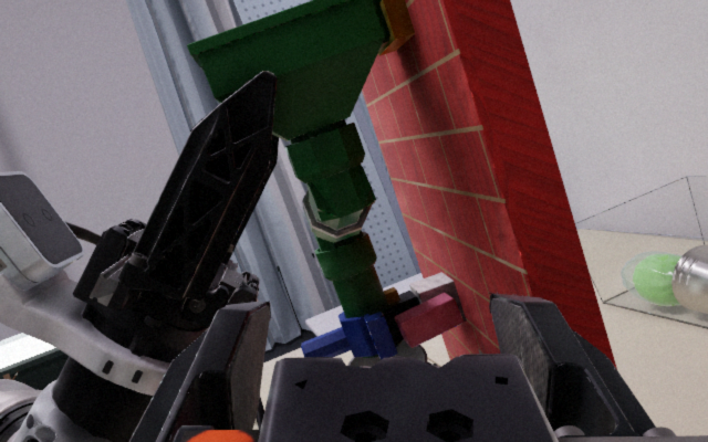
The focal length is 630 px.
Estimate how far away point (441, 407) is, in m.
0.08
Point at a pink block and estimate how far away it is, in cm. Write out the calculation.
Location: (428, 321)
Edges: (401, 333), (457, 306)
Apparent span = sqrt((457 - 401)^2 + (333 - 306)^2) = 62 px
Real span: about 3.0 cm
Distance from the camera = focal length * real span / apparent span = 630 * 3.0 / 62 = 30.5 cm
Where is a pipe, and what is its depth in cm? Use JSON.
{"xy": [345, 271], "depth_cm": 30.6}
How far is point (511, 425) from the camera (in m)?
0.07
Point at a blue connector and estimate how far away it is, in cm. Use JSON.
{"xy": [365, 339], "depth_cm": 31.1}
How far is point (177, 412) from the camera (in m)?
0.10
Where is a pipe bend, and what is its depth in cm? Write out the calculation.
Location: (339, 178)
Edges: (307, 189), (363, 169)
Apparent span = sqrt((363 - 307)^2 + (189 - 169)^2) = 59 px
Real span: about 2.3 cm
Distance from the camera = focal length * real span / apparent span = 630 * 2.3 / 59 = 24.6 cm
